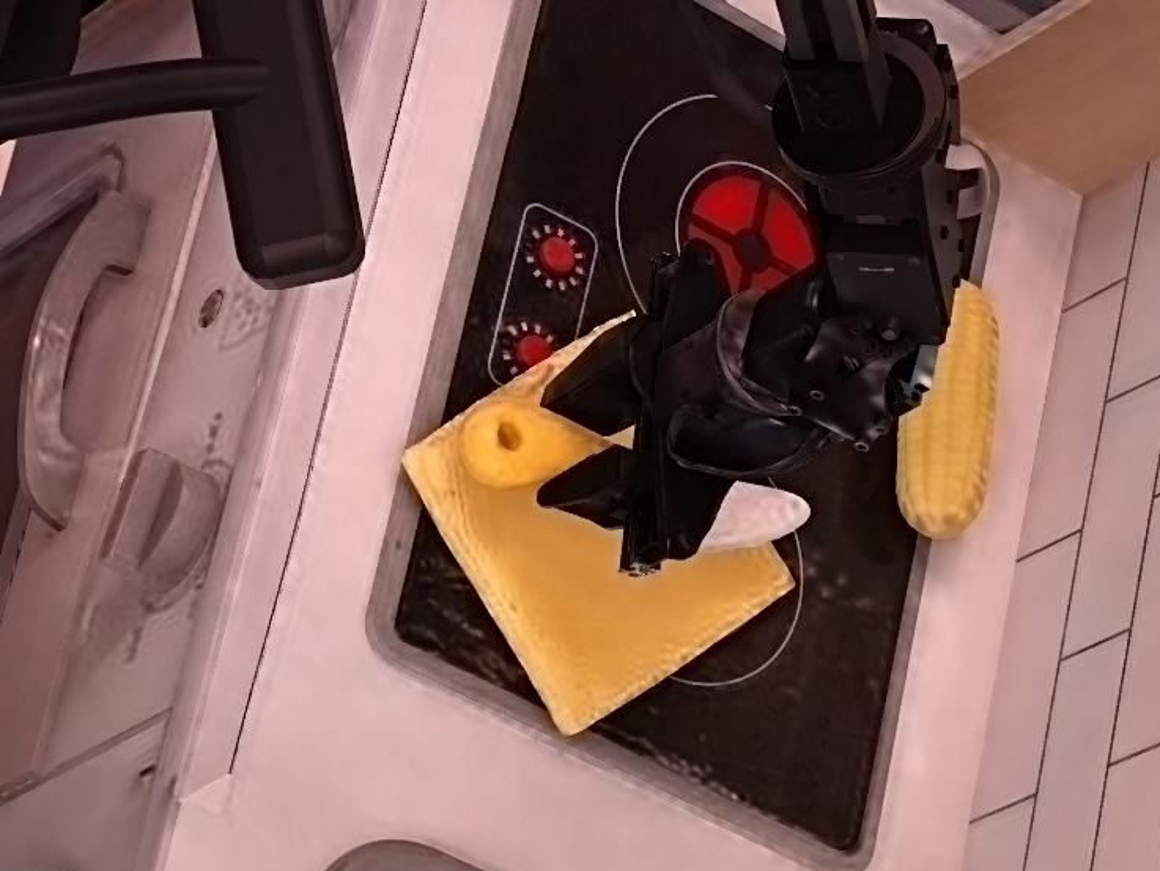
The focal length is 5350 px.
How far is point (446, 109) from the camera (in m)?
1.71
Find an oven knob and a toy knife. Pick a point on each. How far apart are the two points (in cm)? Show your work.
Oven knob: pixel (175, 531), depth ≈ 166.4 cm
Toy knife: pixel (518, 427), depth ≈ 165.0 cm
Offset across the image ≈ 11.2 cm
Depth offset = 166.4 − 165.0 = 1.4 cm
Straight-line distance = √(offset across the image² + depth offset²) = √(11.2² + 1.4²) = 11.3 cm
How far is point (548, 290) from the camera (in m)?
1.71
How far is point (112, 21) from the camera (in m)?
1.93
